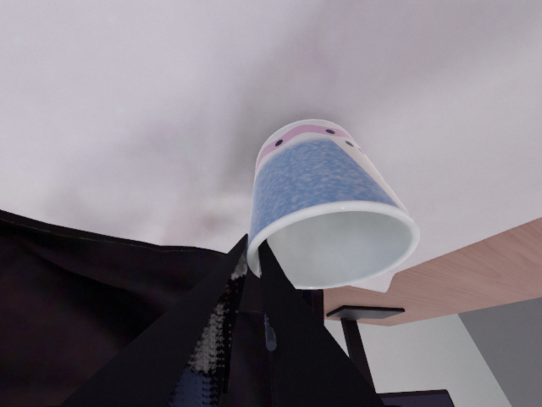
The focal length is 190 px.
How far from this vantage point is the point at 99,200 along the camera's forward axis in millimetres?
180

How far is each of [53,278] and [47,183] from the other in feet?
0.327

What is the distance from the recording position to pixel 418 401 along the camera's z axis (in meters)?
0.571

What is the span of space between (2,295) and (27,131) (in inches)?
6.17

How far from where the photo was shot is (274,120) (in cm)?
14.9

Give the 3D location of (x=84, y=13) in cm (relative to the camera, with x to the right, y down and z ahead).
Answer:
(-10.0, -10.1, 10.3)

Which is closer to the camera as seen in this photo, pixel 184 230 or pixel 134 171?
pixel 134 171

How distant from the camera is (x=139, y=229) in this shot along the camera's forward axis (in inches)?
8.12

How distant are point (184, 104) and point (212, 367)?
15.1 cm

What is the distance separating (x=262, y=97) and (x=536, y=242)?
1.607ft

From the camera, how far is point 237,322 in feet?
0.873

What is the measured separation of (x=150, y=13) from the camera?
10.3 cm

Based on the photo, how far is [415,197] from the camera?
0.712ft

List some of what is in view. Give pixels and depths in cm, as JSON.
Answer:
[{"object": "coffee cup", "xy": [294, 203], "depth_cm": 7.7}]

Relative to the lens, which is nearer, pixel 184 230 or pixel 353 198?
pixel 353 198

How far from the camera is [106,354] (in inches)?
7.60

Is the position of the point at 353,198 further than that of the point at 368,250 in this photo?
No

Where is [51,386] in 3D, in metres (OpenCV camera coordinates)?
(-0.202, 0.167, 0.177)
